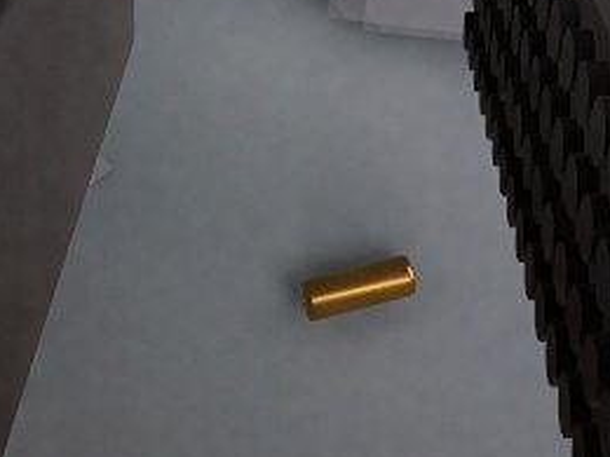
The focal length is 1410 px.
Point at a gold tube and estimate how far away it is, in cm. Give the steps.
Pixel: (374, 282)
Endpoints: (302, 302), (414, 273)
Span in the image = sqrt((414 - 302)^2 + (302 - 273)^2) = 116 px
Physical span: about 2.0 cm
Depth = focal length * physical span / span in the image = 1410 * 2.0 / 116 = 24.3 cm
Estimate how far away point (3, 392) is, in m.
0.066
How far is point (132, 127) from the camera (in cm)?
26.3
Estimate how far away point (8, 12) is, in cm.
6.5
